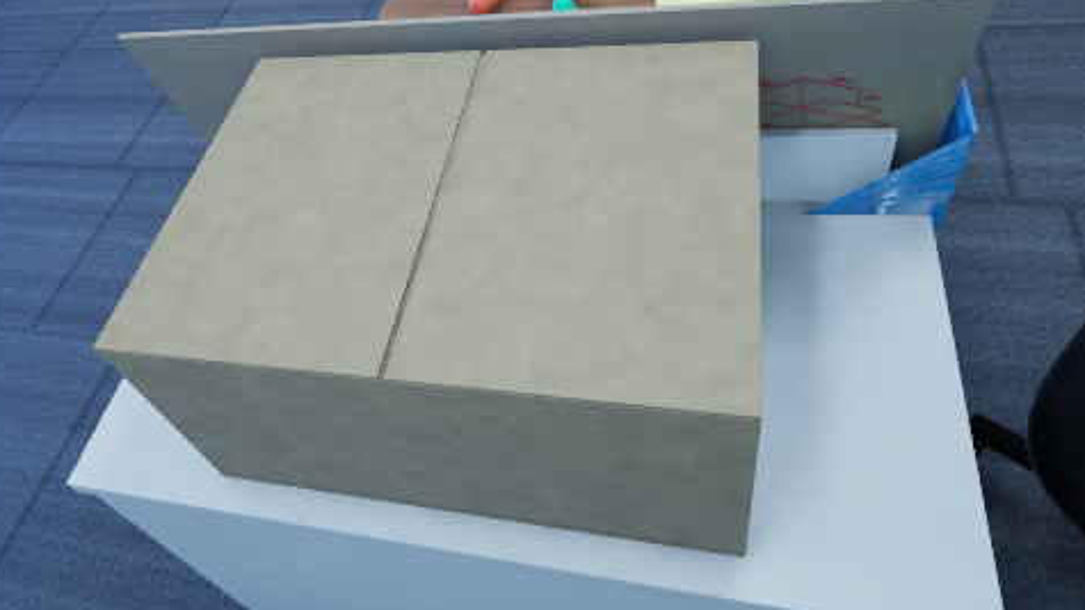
The cardboard box measures 50 cm across.
The depth at the cardboard box is 61 cm.
